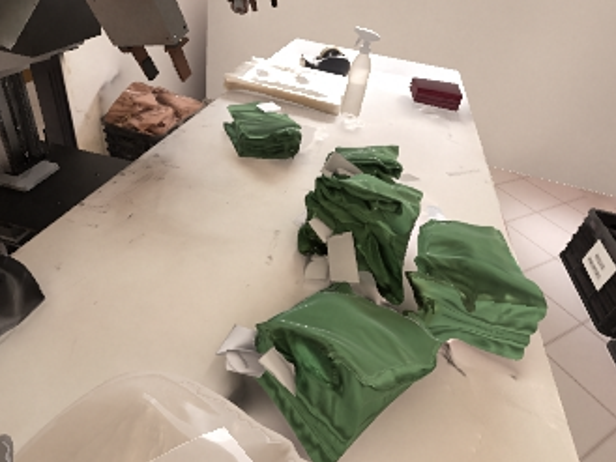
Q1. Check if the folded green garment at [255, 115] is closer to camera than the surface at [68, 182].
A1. Yes.

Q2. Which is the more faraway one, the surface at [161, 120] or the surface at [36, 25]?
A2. The surface at [161, 120].

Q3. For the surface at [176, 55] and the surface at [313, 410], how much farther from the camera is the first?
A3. 199mm.

